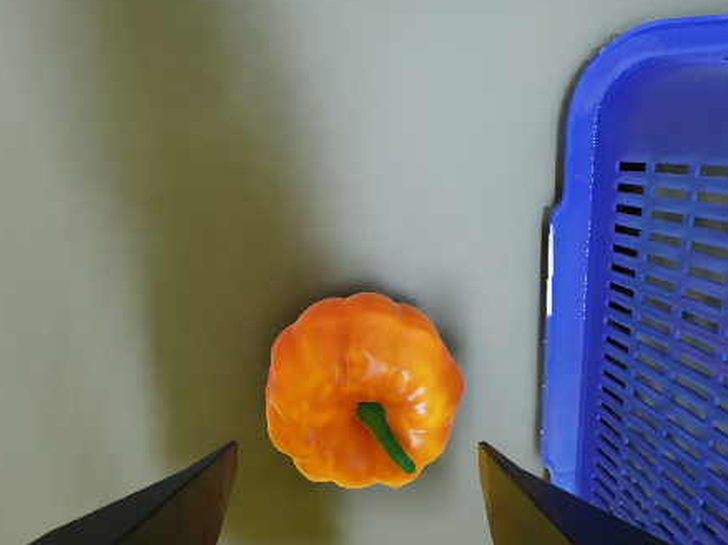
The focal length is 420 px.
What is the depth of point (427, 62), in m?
0.16
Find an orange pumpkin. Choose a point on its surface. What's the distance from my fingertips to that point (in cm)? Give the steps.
Where the fingertips would meet: pixel (358, 481), depth ≈ 14.9 cm
Orange pumpkin: pixel (371, 354), depth ≈ 14.9 cm
Ahead = object depth - fingertip depth = 14.9 - 14.9 = 0.0 cm
Right of the fingertips ≈ 0.5 cm
Down from the fingertips ≈ -4.6 cm
Distance = sqrt(ahead^2 + right^2 + down^2) = sqrt(0.0^2 + 0.5^2 + (-4.6)^2) = 4.6 cm
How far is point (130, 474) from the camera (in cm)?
21.0
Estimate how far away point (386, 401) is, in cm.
15.3
